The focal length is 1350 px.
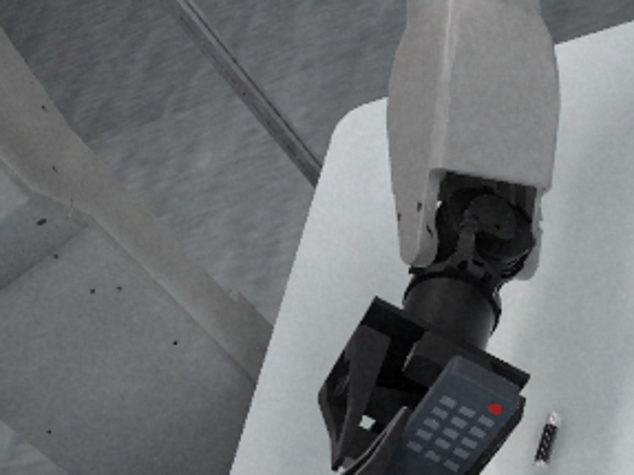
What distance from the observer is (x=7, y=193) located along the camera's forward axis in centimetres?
96.6

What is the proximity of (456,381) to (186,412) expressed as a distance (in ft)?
1.93

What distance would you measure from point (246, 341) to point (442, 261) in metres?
0.42

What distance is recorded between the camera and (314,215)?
1.26 metres

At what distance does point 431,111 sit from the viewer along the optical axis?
87.2 centimetres

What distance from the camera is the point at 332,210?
125.3 cm

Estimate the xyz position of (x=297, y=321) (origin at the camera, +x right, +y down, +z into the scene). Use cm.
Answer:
(-1.7, 7.3, 117.5)

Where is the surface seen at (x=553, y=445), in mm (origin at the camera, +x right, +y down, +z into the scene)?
(162, 143, 920)

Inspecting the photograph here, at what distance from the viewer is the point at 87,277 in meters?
1.09

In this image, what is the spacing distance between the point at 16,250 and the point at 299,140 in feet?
2.05

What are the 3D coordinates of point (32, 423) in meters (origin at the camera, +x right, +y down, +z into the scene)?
(-0.243, 0.158, 1.156)

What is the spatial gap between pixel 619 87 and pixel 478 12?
292 mm

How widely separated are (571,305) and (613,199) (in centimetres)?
10.3

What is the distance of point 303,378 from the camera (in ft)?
3.67

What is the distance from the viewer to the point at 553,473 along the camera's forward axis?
91.0 cm

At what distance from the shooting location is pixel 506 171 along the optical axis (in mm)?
878

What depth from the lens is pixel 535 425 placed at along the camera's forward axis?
947mm
